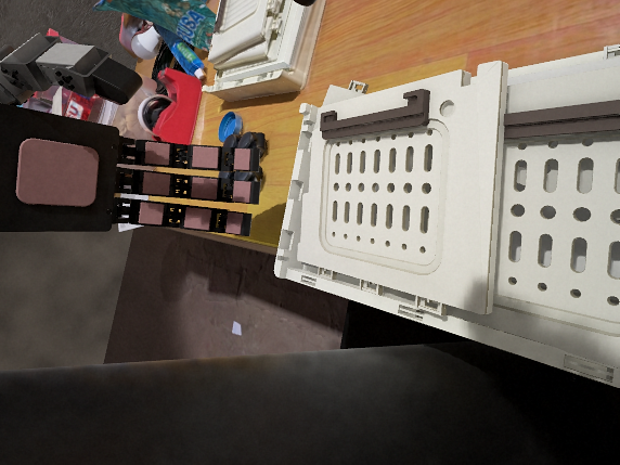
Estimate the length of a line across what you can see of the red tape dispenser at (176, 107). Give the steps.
True size ≈ 11.2 cm
Edges: (144, 100), (198, 112)
Size in pixels = √((198 − 144)² + (112 − 100)²) = 55 px
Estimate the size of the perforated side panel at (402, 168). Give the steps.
True size ≈ 17.8 cm
Edges: (394, 289), (408, 83)
Size in pixels = √((408 − 394)² + (289 − 83)²) = 206 px
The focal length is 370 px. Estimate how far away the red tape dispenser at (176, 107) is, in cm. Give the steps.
Distance = focal length × true size ÷ size in pixels = 370 × 11.2 ÷ 55 = 75.3 cm
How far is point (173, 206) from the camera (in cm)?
43.3
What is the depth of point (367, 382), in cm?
24.1
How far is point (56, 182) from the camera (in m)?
0.337
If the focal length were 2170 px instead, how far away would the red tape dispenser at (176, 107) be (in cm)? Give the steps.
Distance = focal length × true size ÷ size in pixels = 2170 × 11.2 ÷ 55 = 441.9 cm
